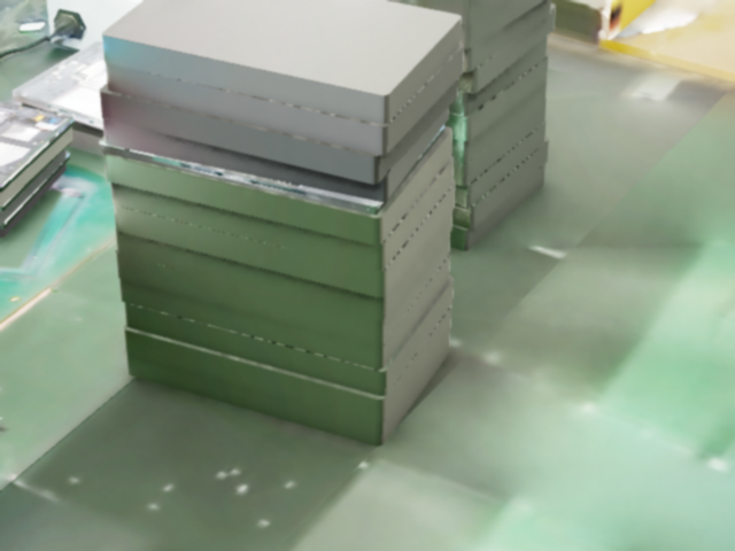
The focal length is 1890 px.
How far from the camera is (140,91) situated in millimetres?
1506

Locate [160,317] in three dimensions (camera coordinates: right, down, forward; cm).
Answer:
(-17.8, 3.6, 162.5)

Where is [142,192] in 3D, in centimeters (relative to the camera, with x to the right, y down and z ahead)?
(-18.5, -6.9, 155.5)

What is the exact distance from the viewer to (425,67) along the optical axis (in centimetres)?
147.2

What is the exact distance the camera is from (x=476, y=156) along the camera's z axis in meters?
1.799

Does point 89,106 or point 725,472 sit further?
point 89,106

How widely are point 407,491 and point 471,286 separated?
31.0cm

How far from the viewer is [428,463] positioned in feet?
5.157

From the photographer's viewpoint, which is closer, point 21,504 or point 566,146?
point 21,504

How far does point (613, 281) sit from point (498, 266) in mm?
111

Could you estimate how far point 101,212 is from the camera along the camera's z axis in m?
1.902

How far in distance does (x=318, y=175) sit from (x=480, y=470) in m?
0.287

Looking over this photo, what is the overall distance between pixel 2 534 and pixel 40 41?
0.812 meters

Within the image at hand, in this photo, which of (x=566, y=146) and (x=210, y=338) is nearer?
(x=210, y=338)

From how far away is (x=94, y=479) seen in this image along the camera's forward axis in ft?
5.103

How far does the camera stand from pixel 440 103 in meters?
1.534

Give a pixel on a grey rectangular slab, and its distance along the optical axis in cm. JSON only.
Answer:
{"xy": [184, 99], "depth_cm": 149.0}

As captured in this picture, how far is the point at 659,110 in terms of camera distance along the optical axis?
6.838 feet
